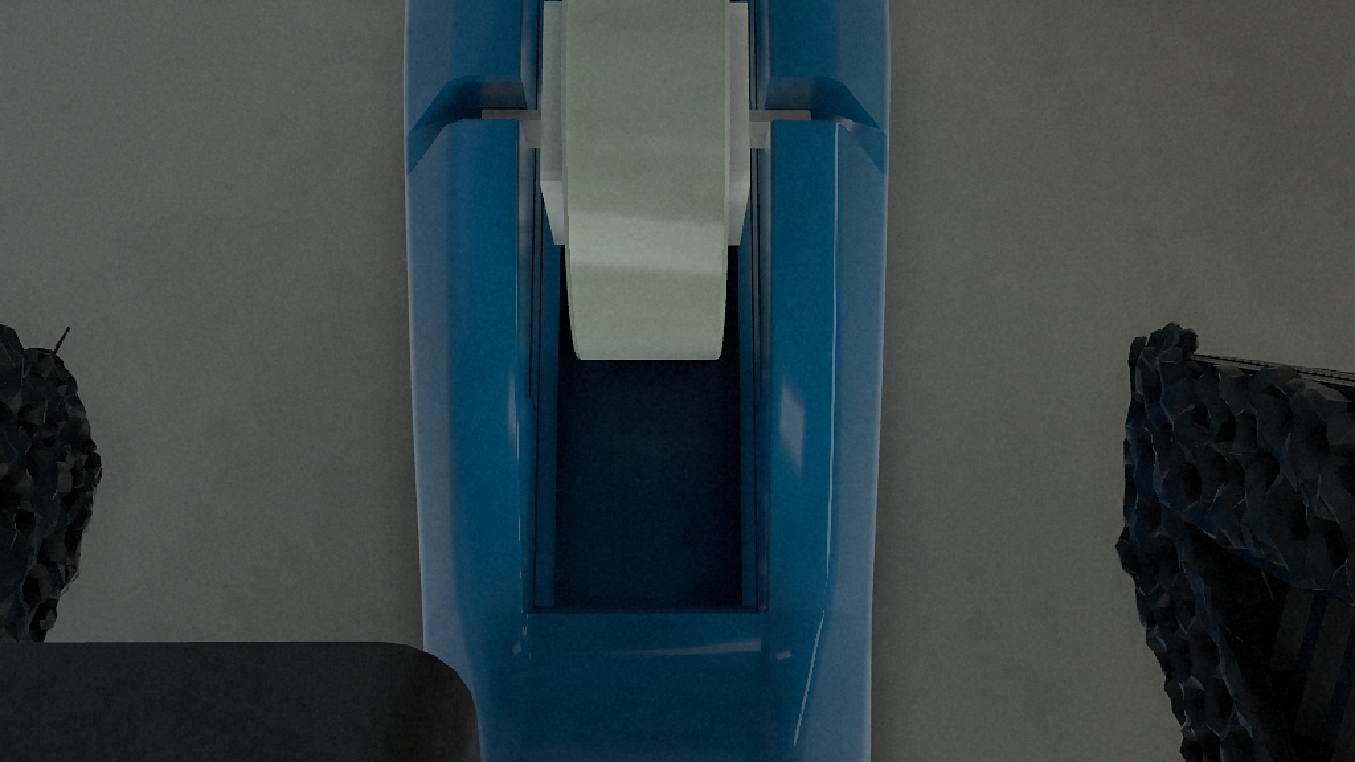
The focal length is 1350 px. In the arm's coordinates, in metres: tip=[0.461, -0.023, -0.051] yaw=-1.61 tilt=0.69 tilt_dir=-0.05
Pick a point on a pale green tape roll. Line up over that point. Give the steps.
Pale green tape roll: pixel (655, 105)
Going straight down, the gripper lands at: (615, 486)
Gap right in the image: about 0.005 m
Gap up in the image: about 0.024 m
Image right, in the arm's axes = (cos(yaw), sin(yaw)) = (cos(-1.61), sin(-1.61)) = (-0.039, -0.999)
Image up, in the arm's axes = (-sin(yaw), cos(yaw)) = (0.999, -0.039)
Move = gap right * image right + gap up * image up = 0.005 * (-0.039, -0.999) + 0.024 * (0.999, -0.039) = (0.024, -0.006) m
New position = tip + move = (0.461, -0.023) + (0.024, -0.006) = (0.485, -0.029) m
Distance to move = sqrt(0.024^2 + (-0.006)^2) = 0.025 m
Lined up already (within 0.02 m)? 0.025 >= 0.02, so no
